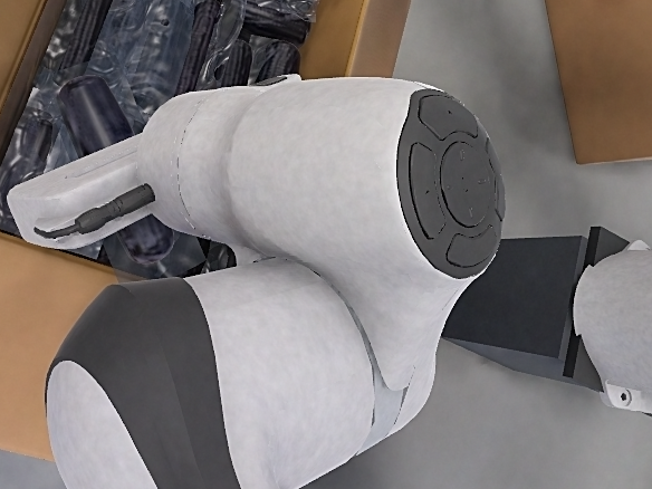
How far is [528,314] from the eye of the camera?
0.726 meters

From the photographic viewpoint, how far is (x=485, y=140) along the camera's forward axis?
231 mm

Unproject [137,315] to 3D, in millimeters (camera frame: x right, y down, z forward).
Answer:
(-68, 24, 193)

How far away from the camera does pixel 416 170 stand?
0.199 m

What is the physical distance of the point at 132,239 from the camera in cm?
40.9

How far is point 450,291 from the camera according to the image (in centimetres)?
22.7

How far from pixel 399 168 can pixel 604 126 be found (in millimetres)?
852

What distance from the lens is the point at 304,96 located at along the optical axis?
228 millimetres

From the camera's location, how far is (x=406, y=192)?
0.198m

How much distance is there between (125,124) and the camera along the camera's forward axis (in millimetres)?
402

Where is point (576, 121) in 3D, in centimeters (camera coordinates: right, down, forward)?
(38.3, -21.0, 97.4)

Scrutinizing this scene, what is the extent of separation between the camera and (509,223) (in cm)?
91.6

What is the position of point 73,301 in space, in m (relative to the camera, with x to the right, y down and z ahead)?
(-0.191, 0.042, 0.394)
